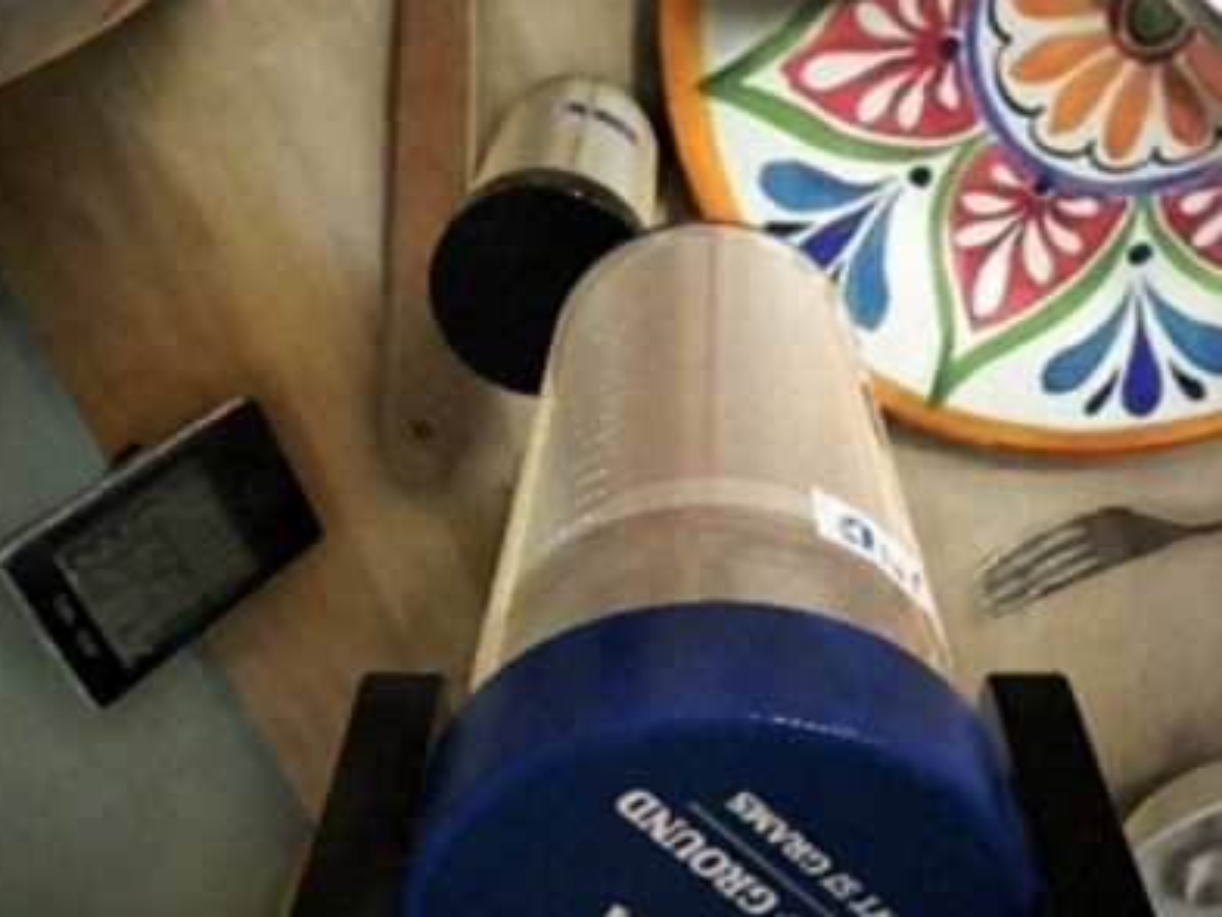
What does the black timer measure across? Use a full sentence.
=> The physical width of the black timer comes out to 0.059 m.
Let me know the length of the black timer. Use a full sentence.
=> The span of the black timer along its longest direction is 0.091 m.
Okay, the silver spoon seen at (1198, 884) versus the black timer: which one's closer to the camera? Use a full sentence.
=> The silver spoon seen at (1198, 884) and the black timer differ in depth, and the closer of them is the black timer.
